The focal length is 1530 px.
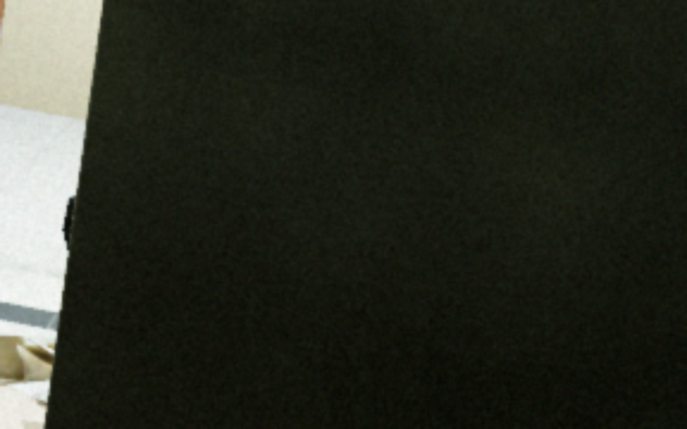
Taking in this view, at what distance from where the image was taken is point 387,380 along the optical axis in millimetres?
1962

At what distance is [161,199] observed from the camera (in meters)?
1.905

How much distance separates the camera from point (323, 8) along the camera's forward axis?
1.823 m

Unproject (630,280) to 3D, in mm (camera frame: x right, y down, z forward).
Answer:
(357, 81, 1905)

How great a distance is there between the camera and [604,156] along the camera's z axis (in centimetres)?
185.9

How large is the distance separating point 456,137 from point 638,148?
21.9 cm

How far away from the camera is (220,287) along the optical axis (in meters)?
1.936

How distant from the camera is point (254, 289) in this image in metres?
1.935

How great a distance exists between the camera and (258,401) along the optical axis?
198.1 cm

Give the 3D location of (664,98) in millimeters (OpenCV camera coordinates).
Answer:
(384, -139, 1834)

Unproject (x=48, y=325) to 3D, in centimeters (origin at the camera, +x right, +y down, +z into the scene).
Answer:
(-81.2, 30.6, 421.2)

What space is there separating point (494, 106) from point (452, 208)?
13.9 centimetres

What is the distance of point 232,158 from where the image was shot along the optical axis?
1884 mm

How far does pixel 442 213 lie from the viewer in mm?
1891
